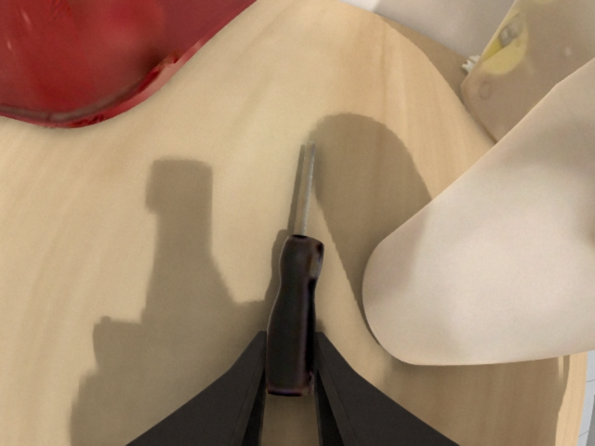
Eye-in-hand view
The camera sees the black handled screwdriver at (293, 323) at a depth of 97 millimetres.
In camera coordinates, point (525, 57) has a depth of 145 millimetres.
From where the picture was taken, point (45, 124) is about 122 millimetres away.
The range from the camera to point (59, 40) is 90 millimetres.
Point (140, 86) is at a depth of 146 millimetres.
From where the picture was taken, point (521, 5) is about 131 millimetres away.
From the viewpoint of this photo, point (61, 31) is 87 millimetres away.
